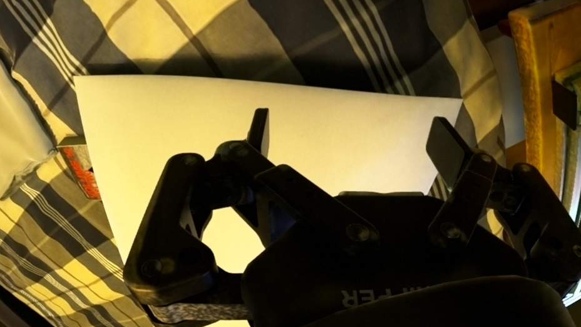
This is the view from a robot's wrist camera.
gripper-frame in-plane gripper move to the point at 141,210: left by 19.8 centimeters and down by 15.3 centimeters
the point at 566,106 horizontal side vs hand: right
end effector advance needed to reach the point at 390,59: 14.7 centimeters
jaw tips to the point at 566,106 forward along the gripper's axis: 4.7 centimeters
fingertip approach distance the point at 141,210: 7.7 centimeters
